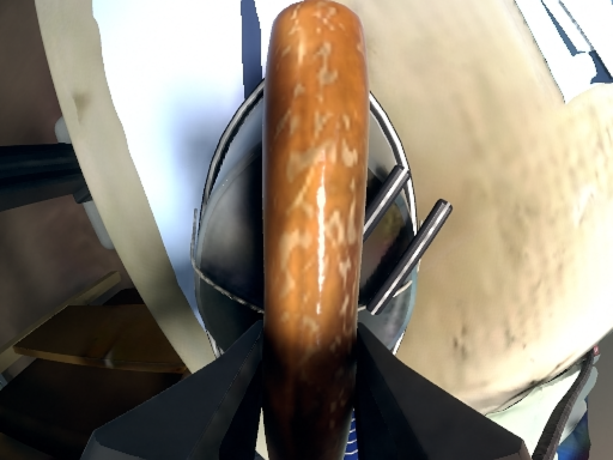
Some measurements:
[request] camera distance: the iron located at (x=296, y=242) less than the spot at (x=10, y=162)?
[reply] Yes.
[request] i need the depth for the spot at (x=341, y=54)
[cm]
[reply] 7.8
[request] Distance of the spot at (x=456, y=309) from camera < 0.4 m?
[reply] Yes.
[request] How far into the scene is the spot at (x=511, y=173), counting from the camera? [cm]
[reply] 19.2
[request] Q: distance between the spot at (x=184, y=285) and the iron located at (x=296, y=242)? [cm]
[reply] 16.1
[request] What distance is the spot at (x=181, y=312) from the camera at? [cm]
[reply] 22.3
